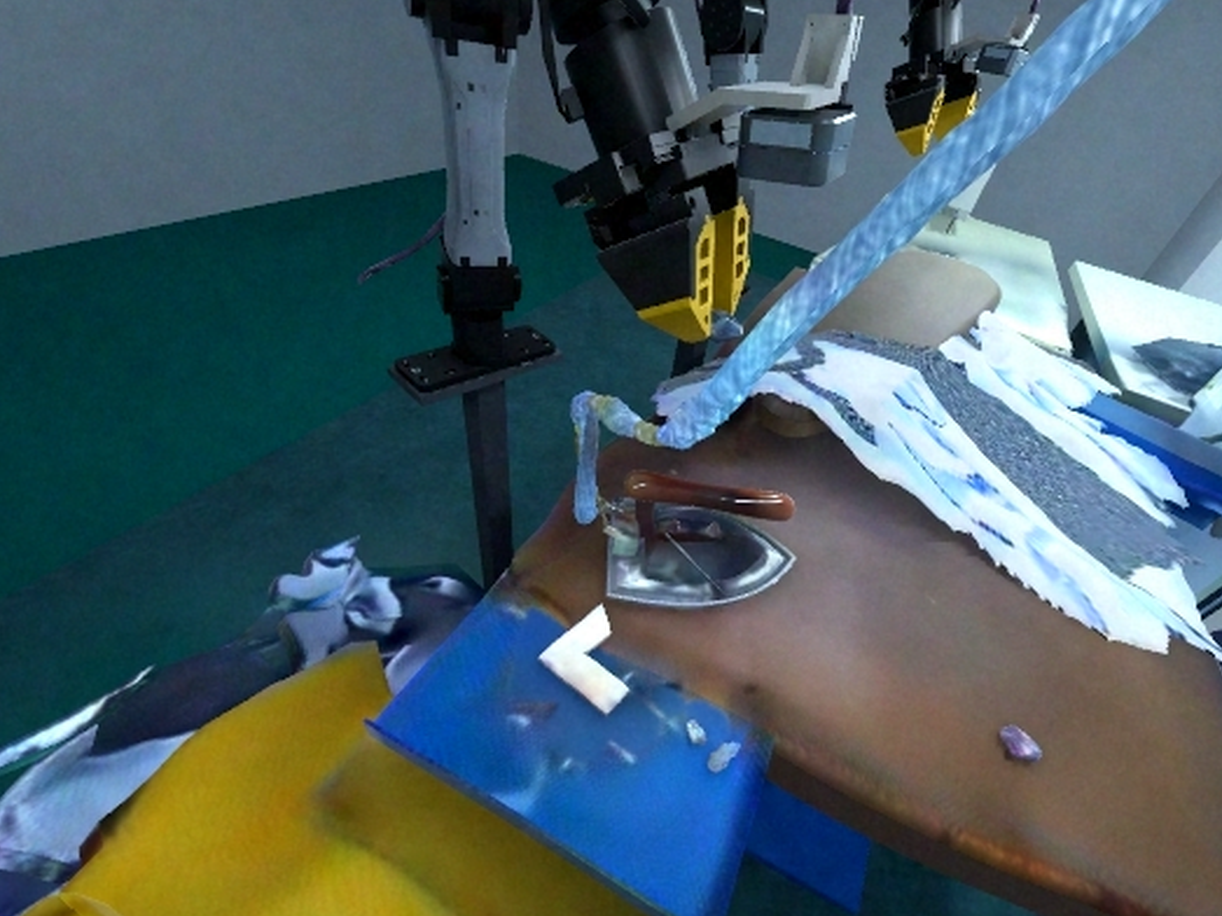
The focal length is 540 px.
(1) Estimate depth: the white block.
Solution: Approximately 0.436 metres.
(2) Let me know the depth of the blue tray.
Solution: Approximately 0.423 metres.
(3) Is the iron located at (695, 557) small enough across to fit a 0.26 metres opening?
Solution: Yep.
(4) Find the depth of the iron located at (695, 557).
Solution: Approximately 0.518 metres.
